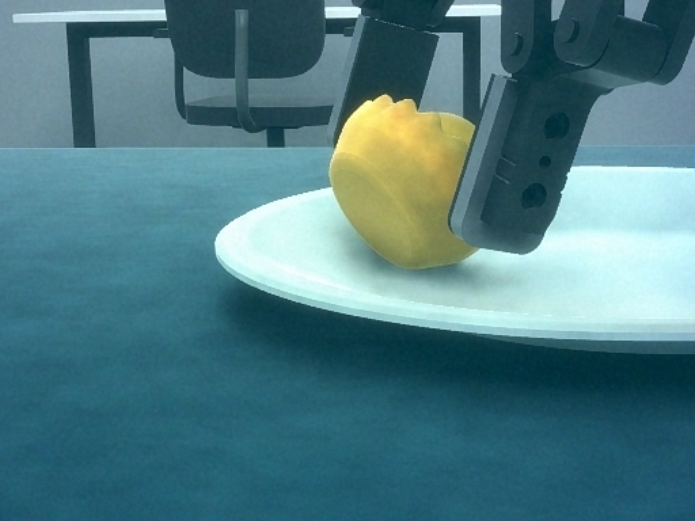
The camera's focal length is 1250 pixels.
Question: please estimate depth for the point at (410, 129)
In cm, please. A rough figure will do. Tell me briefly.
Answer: Close to 30 cm.

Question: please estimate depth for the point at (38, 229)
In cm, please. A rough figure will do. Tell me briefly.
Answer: Close to 40 cm.

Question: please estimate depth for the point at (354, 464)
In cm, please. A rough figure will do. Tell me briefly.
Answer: Close to 19 cm.

